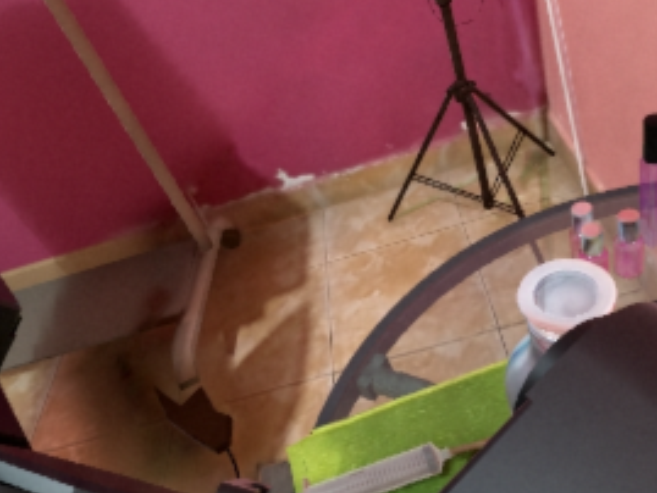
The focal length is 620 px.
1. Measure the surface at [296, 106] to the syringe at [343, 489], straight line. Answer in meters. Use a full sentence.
Measured point to point, the surface at [296, 106] and the syringe at [343, 489] are 1.48 m apart.
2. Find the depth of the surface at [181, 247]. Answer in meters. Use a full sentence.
Measured from the camera, the surface at [181, 247] is 2.02 m away.
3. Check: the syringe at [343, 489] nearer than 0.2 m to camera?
No
